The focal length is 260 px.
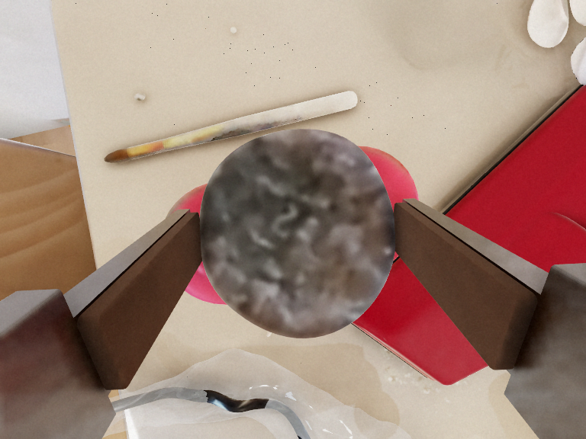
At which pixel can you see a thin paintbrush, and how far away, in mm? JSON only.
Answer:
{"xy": [345, 102], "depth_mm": 204}

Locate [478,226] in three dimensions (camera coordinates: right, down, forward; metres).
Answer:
(0.134, 0.005, 0.188)

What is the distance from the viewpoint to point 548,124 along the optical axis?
19.4cm

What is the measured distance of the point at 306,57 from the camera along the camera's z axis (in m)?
0.213

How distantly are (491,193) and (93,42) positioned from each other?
33.6 cm

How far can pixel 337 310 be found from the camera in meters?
0.080

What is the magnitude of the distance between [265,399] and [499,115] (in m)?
0.296

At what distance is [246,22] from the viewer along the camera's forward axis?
21.3 centimetres

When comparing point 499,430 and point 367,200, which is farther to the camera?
point 499,430

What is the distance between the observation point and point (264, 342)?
8.44 inches

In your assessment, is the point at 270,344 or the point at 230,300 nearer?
the point at 230,300

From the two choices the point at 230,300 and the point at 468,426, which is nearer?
the point at 230,300

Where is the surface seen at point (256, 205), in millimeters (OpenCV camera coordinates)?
(-11, -4, 80)

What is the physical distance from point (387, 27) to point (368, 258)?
8.81 inches

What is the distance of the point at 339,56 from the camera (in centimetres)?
21.4

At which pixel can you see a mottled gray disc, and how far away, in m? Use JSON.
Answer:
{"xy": [296, 220], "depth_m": 0.080}

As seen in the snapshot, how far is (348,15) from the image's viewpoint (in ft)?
0.700

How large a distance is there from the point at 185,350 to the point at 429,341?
0.189 metres

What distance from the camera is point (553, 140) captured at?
0.626 ft
